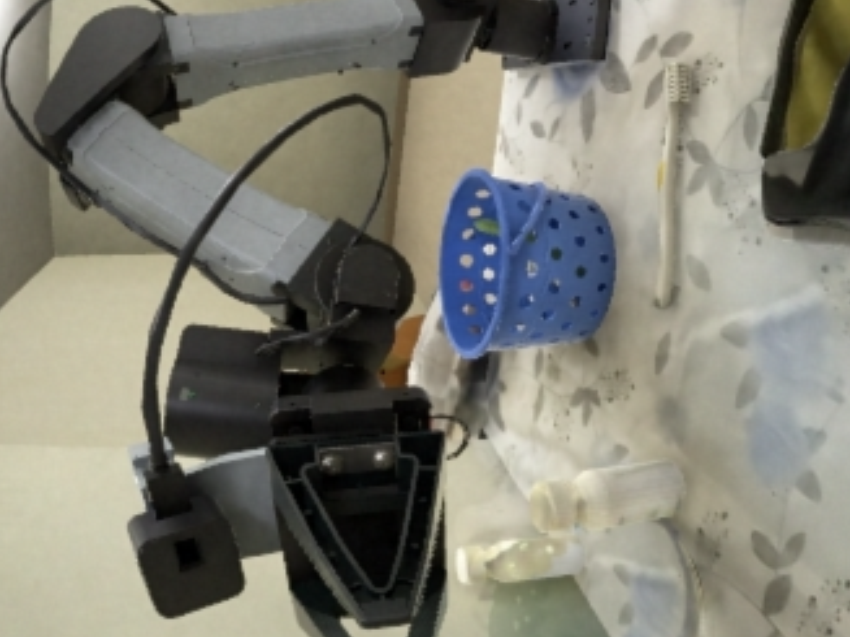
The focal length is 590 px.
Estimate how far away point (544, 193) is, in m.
0.416
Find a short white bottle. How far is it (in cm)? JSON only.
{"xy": [640, 495], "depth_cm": 33.9}
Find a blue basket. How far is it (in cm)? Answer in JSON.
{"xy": [536, 206], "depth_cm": 40.3}
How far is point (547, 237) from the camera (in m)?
0.410
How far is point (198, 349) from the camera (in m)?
0.301
